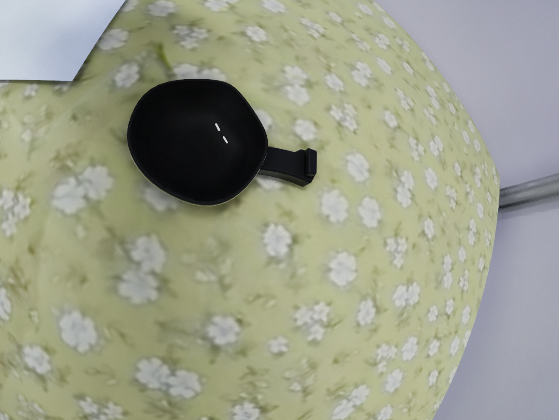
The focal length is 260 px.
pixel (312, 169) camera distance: 0.145 m
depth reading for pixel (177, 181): 0.124 m
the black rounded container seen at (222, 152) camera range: 0.139 m
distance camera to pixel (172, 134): 0.128 m
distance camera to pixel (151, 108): 0.116 m
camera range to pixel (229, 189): 0.129 m
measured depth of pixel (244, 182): 0.126 m
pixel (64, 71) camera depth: 0.103 m
